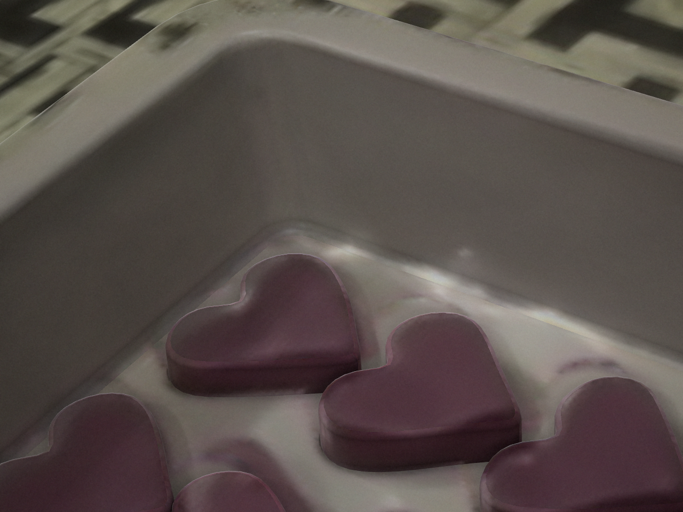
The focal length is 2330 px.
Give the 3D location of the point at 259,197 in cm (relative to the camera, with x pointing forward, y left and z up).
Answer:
(54.9, 1.9, 1.4)

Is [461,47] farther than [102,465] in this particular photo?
Yes

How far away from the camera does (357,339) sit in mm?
506

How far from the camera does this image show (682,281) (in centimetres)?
49.7

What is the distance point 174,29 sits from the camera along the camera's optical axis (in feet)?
1.773

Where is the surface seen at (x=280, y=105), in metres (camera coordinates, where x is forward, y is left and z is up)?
(0.543, 0.014, 0.035)

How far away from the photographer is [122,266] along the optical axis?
51.4 cm

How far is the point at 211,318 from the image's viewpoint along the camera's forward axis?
20.20 inches

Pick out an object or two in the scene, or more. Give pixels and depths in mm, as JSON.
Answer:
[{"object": "purple heart cookie", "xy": [428, 396], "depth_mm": 486}]

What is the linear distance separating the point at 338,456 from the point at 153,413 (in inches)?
1.76

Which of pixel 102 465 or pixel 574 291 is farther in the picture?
pixel 574 291

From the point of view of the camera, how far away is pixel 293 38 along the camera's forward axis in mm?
536

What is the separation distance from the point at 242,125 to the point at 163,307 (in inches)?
1.90

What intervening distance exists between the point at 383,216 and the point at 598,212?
5.8 cm

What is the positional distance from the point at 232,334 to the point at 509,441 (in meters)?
0.068

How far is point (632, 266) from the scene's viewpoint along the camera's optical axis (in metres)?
0.503

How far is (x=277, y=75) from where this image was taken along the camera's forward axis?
21.29 inches
